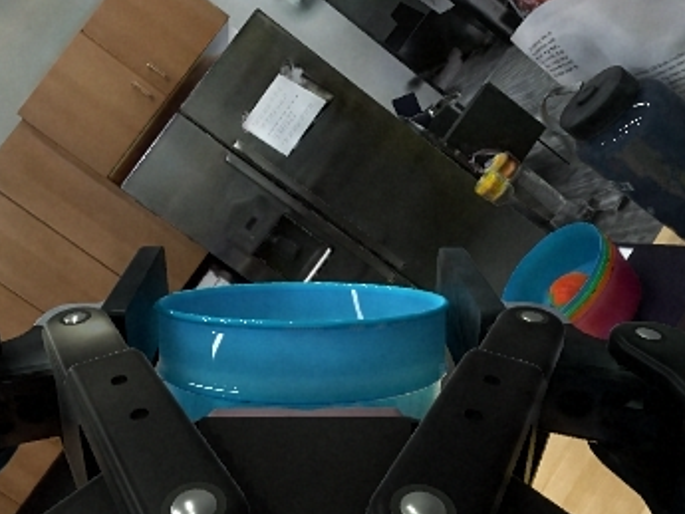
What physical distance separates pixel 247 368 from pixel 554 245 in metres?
0.566

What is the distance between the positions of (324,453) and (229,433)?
0.014 meters

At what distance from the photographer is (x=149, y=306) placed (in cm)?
13.6

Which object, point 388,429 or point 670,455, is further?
point 670,455

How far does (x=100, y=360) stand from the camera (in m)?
0.089

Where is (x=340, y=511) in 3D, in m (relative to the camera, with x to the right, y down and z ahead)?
(-0.001, 0.030, 0.073)

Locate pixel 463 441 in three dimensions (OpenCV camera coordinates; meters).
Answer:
(0.015, 0.023, 0.076)

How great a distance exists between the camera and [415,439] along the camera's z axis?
0.076m

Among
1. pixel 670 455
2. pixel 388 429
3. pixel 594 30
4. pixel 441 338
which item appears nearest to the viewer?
pixel 388 429

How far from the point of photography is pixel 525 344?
4.14 inches

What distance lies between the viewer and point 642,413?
11.0 cm

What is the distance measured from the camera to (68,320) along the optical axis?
0.349 ft

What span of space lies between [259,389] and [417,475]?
53mm

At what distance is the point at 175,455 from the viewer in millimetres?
71

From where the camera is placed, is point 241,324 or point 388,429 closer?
point 388,429

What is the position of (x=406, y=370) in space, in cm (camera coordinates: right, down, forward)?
(1.3, 2.3, 12.5)

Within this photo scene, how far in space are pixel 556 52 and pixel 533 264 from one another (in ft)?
0.712

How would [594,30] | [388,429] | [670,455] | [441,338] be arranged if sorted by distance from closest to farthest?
[388,429], [670,455], [441,338], [594,30]

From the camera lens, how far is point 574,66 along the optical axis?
59.0cm

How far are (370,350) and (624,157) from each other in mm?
475

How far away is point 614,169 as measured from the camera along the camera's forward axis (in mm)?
534

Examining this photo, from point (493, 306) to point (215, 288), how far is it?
85 millimetres

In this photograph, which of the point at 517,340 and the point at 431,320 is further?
the point at 431,320
